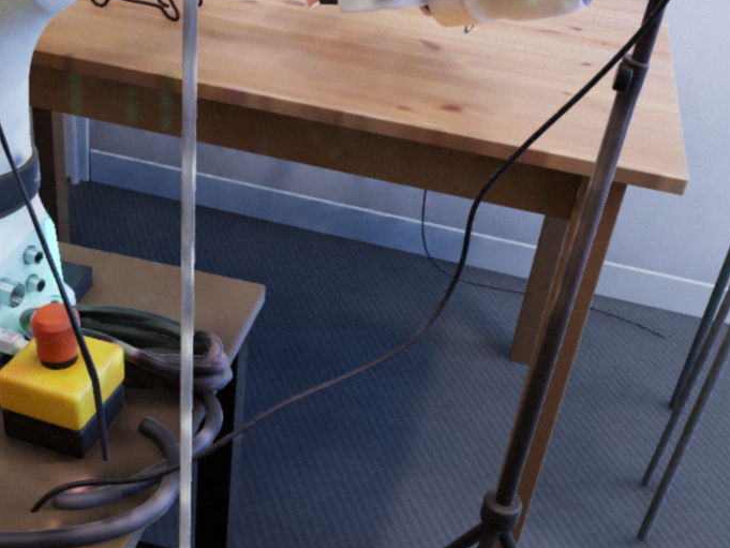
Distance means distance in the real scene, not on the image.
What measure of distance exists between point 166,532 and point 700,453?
96.8 centimetres

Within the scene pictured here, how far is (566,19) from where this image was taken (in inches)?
53.04

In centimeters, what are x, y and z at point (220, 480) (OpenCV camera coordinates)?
(-16.6, 23.7, 106.0)

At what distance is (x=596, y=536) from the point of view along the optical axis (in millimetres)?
1517

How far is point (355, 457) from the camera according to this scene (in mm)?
1600

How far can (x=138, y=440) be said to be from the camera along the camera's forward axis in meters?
0.753

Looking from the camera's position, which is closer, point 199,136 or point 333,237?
point 199,136

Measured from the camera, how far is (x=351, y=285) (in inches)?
80.92

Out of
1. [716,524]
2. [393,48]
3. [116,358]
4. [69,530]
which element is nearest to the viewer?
[69,530]

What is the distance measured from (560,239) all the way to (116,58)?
3.178 feet

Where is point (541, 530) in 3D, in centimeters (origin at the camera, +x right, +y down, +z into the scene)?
(28.4, 41.2, 151.3)

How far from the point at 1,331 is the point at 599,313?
1548 mm

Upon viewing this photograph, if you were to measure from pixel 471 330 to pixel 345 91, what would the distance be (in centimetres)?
103.2

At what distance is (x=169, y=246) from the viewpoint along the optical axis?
82.80 inches

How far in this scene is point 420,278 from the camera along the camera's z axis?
6.946 feet

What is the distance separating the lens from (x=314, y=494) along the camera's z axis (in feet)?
4.966

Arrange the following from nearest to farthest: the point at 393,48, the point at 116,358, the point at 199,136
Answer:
the point at 116,358, the point at 199,136, the point at 393,48

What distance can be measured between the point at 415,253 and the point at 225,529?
46.93 inches

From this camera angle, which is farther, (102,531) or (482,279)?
(482,279)

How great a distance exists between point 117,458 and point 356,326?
1.208 meters

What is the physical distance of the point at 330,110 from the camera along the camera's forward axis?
97.1 cm

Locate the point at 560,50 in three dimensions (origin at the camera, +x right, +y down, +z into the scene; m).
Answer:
(0.252, -0.289, 1.221)

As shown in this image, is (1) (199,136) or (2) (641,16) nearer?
(1) (199,136)
